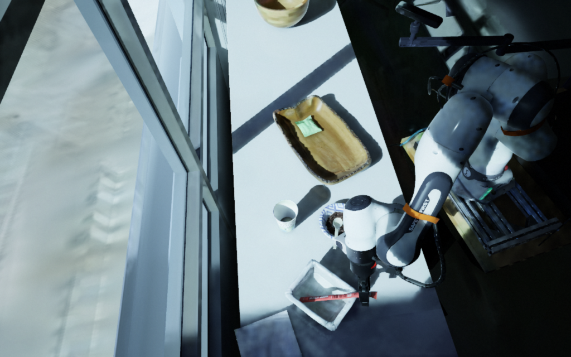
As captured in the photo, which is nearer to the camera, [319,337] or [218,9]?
[319,337]

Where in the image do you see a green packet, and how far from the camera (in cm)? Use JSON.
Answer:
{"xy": [311, 128], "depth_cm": 153.1}

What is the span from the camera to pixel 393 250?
825mm

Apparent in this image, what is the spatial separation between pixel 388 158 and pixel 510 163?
0.47 m

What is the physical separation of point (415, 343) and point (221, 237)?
0.95 metres

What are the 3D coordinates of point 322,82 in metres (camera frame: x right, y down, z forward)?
(0.176, -0.461, 1.725)

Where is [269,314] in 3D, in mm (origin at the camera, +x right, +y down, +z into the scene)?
(-52, 443, 1169)

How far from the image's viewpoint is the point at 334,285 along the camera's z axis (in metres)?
1.18

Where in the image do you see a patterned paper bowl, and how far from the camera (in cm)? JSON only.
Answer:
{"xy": [324, 217], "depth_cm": 131.6}

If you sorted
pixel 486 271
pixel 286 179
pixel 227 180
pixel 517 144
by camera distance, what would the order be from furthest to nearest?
pixel 227 180, pixel 286 179, pixel 486 271, pixel 517 144

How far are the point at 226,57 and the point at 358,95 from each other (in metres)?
1.20

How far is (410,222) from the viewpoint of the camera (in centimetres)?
79.9

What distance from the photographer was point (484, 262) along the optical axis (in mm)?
1215

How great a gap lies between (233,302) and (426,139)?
4.465 ft

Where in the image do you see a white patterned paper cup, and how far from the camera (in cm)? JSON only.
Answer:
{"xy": [288, 220], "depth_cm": 133.7}

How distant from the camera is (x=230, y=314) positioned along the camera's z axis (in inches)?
65.73

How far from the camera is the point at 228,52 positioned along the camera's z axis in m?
1.89

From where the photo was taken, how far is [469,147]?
0.75 metres

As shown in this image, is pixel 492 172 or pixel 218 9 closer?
pixel 492 172

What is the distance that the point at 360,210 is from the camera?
35.15 inches

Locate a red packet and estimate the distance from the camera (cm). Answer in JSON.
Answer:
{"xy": [350, 295], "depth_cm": 109.0}
